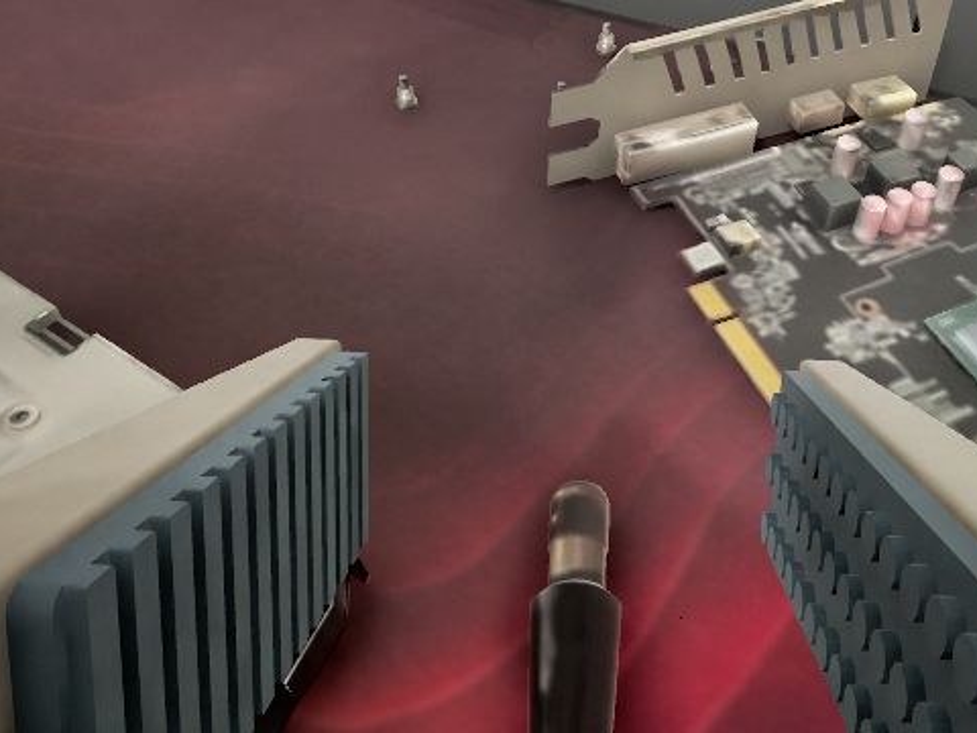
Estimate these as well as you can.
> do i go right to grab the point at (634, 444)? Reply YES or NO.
YES
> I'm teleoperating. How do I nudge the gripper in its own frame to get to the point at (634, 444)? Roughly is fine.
Using the gripper's own axes, the move from the fingertips to the point at (634, 444) is 1 cm to the right, 3 cm down and 10 cm forward.
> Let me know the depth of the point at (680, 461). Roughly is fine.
It's 20 cm away.
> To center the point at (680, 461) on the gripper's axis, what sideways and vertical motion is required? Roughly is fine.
To center the point at (680, 461) on the tool axis, the gripper moves 2 cm to the right and 3 cm down.
